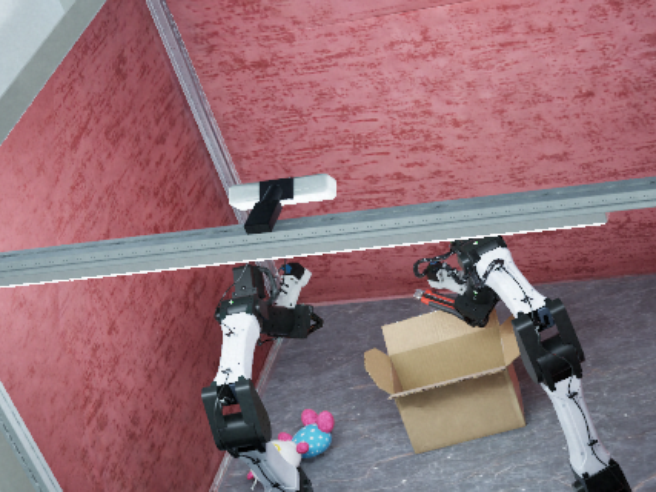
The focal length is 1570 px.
- Now find how far the surface at x=17, y=349 is from the brown cardboard box seen at x=458, y=386.
(1) 0.46 m (2) 0.24 m (3) 0.87 m
- 3
- What is the depth value of the brown cardboard box seen at x=458, y=386?
(1) 3.08 m (2) 1.41 m
- 1
- In this photo, does the surface at x=561, y=71 lie less than 8 m from the point the shot was taken from?
(1) Yes (2) No
- 1
- What's the camera's distance to the surface at x=17, y=349?
(1) 11.95 m (2) 4.51 m (3) 2.77 m (4) 7.34 m
- 3
